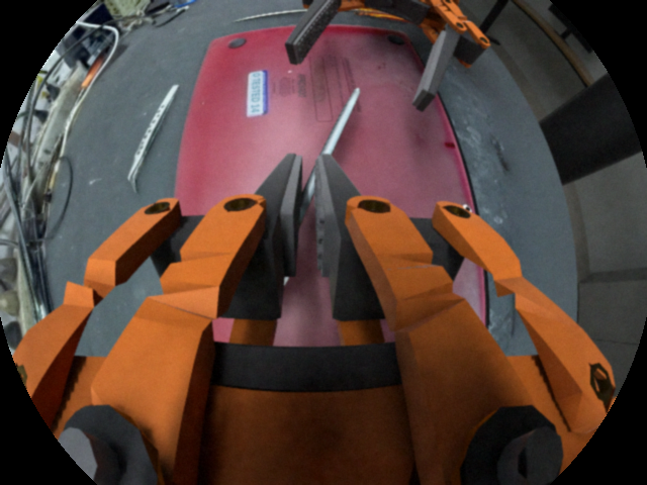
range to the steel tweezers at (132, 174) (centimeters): 14.1
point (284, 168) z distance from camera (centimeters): 7.8
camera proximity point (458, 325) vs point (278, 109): point (458, 325)
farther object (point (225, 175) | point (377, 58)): point (377, 58)
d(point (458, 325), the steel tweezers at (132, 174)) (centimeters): 22.4
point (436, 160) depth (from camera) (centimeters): 14.4
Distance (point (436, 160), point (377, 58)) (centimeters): 11.4
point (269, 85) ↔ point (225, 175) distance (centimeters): 8.3
